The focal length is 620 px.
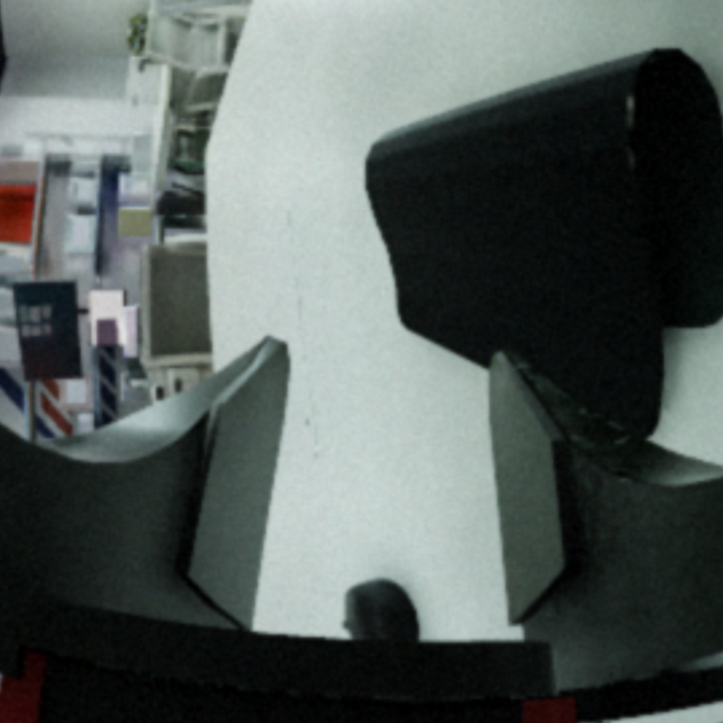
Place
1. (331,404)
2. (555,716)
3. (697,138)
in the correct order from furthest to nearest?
(331,404), (697,138), (555,716)

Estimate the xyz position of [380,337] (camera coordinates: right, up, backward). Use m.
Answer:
(0.013, 0.017, -0.437)

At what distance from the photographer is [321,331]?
0.559 metres

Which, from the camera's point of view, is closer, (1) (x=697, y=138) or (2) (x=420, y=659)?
(2) (x=420, y=659)

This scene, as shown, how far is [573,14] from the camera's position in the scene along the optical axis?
22.9 cm

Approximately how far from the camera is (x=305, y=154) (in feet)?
1.952

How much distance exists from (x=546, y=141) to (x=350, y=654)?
202mm

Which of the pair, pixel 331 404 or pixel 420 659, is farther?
pixel 331 404

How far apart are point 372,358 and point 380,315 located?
0.115 ft

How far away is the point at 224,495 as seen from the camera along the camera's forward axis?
0.099 metres

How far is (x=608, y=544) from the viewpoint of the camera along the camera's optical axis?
70mm

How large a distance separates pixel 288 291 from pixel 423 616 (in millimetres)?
379

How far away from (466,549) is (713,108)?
0.264 metres

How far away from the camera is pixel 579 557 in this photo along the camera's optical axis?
80mm

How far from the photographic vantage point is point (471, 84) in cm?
31.0

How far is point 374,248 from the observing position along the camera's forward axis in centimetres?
44.0

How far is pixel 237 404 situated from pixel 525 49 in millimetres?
245

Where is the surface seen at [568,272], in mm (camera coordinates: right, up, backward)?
(78, 33, -222)

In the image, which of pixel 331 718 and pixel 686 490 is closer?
pixel 331 718

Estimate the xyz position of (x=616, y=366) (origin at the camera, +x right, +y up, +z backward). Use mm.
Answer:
(95, -3, -217)

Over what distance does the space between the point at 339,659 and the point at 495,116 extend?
0.760 feet

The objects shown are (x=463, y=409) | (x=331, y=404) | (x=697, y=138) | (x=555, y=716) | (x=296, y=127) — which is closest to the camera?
(x=555, y=716)

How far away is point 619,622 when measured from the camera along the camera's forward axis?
0.216 ft
